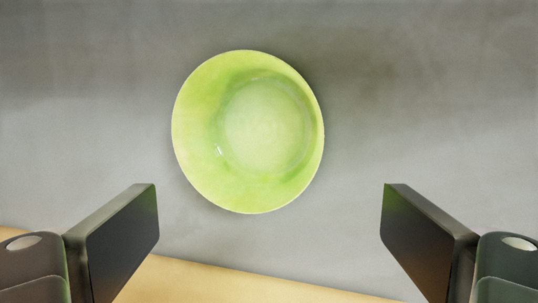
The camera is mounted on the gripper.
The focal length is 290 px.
Which direction along each gripper axis, and how far, to get the fingertips on the green bowl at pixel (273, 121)? (in centimetres) Answer: Right 0.4 centimeters, up 1.3 centimeters and forward 14.5 centimeters.
Find how much the spot at pixel (359, 202) is above or below the end effector axis, per the wrist camera. (in centimetres) Answer: Down 5.3 centimeters.
What is the full left/right, up/down, forward/back move of the jaws toward the spot at pixel (111, 101)? (in centimetres) Answer: Left 16.3 centimeters, up 2.7 centimeters and forward 19.6 centimeters.
Given the gripper's current pointing direction, how far ahead of the fingertips is the spot at pixel (359, 202)? (in centimetres) Answer: Roughly 12.1 centimeters.
Say whether the spot at pixel (89, 56) is less than 18 centimeters from the pincer tips. Yes or no? Answer: No.
